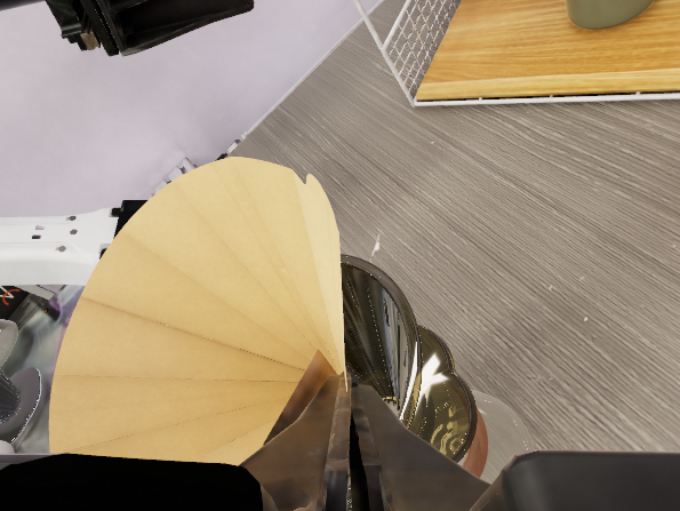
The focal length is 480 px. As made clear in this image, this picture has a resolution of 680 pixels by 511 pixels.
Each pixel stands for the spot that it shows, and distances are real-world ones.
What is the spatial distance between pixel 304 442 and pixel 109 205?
0.758m

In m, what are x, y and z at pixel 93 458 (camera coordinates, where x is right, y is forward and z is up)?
(-0.008, 0.016, -0.007)

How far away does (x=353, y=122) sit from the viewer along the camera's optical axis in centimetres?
58.3

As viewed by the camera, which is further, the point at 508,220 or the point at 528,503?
the point at 508,220

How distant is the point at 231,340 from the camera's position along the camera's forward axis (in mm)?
192

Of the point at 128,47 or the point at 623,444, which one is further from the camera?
the point at 623,444

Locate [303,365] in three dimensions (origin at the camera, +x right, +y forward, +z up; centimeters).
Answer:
(-1.5, 20.4, -4.6)

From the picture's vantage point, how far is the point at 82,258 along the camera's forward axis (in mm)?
410

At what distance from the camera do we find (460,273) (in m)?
0.415

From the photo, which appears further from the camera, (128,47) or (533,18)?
(533,18)

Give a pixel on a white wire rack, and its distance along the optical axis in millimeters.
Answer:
[413, 102], 535 millimeters

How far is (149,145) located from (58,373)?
0.622 meters

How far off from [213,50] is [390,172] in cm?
35.4

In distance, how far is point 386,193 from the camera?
0.501 metres

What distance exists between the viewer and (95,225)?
0.425 metres

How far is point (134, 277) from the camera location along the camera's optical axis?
0.580ft

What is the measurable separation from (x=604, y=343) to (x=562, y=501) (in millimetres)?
366

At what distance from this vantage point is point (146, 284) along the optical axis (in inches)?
7.03
